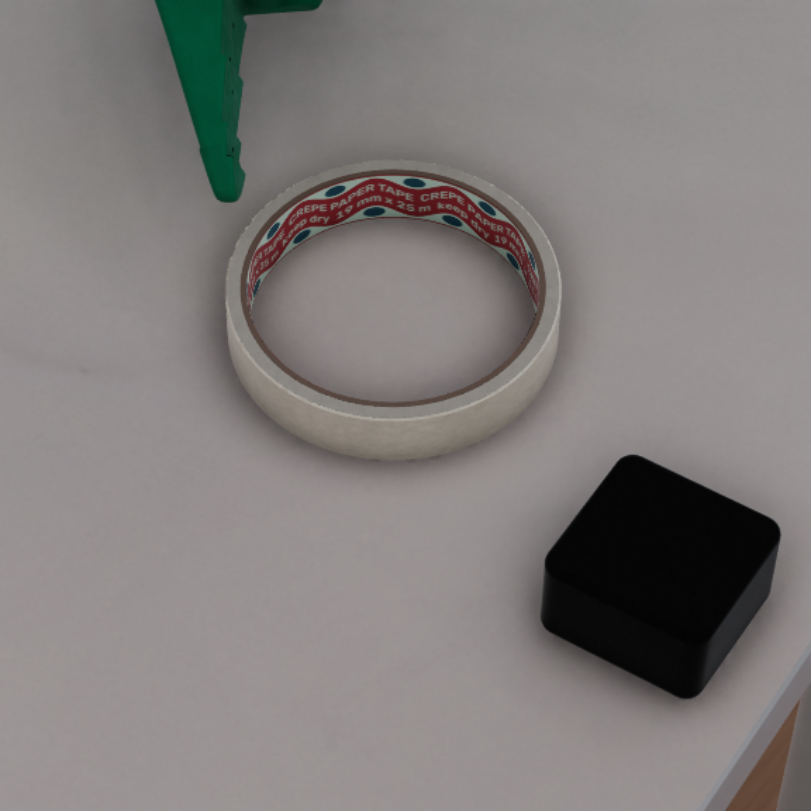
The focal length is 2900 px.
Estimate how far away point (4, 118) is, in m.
0.853
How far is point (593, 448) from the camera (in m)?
0.774
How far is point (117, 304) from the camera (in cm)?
80.9
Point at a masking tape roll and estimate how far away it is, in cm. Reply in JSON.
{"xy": [516, 385], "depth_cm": 76.8}
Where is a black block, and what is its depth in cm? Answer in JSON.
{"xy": [610, 582], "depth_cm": 71.3}
